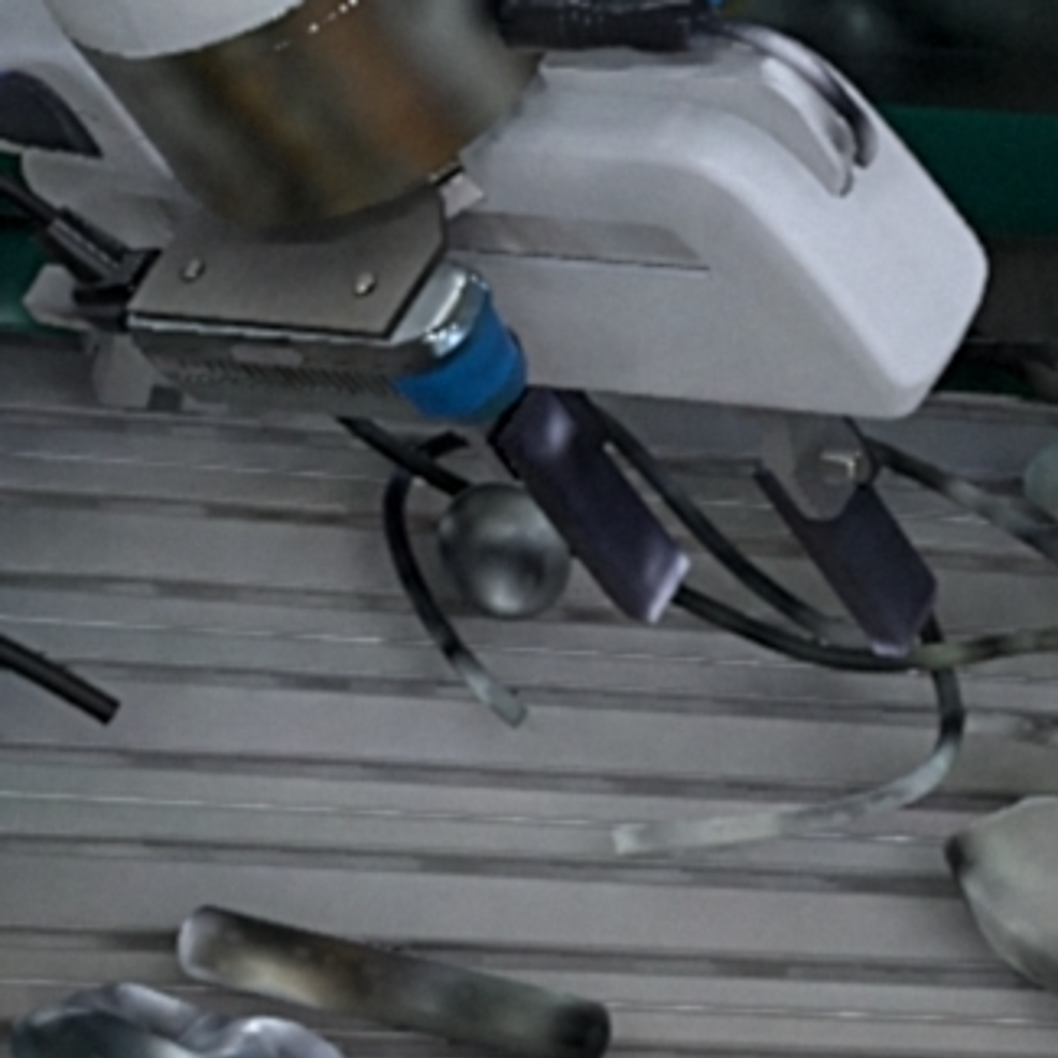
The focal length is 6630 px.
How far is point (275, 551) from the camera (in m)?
1.49
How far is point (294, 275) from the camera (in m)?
1.23
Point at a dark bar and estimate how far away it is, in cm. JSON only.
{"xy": [353, 971], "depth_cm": 136.3}
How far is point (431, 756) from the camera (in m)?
1.45
